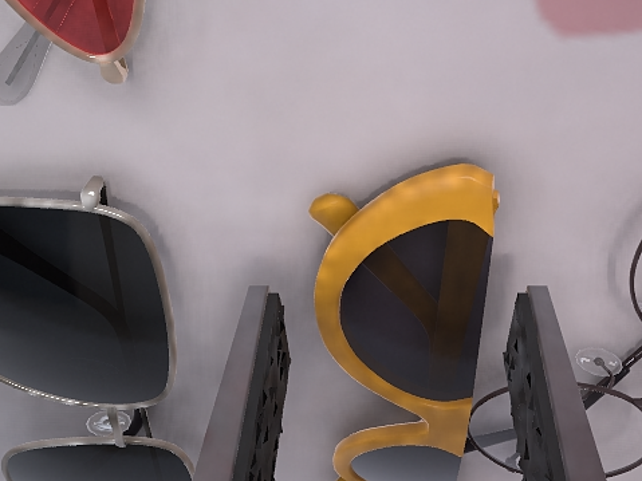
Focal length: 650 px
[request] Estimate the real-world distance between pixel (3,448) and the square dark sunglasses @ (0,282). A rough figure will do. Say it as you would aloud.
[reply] ten centimetres
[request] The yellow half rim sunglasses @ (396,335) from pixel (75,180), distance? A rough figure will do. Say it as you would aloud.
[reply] eight centimetres
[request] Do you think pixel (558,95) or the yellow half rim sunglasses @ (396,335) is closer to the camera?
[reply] pixel (558,95)
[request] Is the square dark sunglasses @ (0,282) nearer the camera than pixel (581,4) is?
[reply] no
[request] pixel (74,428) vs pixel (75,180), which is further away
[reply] pixel (74,428)
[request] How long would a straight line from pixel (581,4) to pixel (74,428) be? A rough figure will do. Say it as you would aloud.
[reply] eighteen centimetres
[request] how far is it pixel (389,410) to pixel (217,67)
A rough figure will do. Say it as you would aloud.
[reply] twelve centimetres
